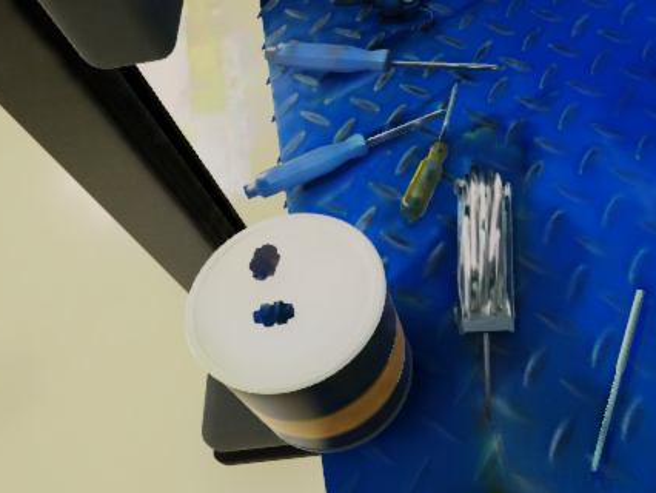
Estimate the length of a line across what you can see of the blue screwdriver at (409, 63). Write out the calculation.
Actual size ≈ 20.5 cm
Opposite edges: (264, 53), (504, 70)
Size in pixels = √((504 − 264)² + (70 − 53)²) = 241 px
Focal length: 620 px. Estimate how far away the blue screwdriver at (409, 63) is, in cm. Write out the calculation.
Distance from the camera = focal length × actual size / size in pixels = 620 × 20.5 / 241 = 52.7 cm
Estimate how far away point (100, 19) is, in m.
0.544
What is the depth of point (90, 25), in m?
0.548
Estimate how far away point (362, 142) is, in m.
0.464
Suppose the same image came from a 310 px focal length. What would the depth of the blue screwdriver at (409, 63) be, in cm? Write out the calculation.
Distance from the camera = focal length × actual size / size in pixels = 310 × 20.5 / 241 = 26.4 cm
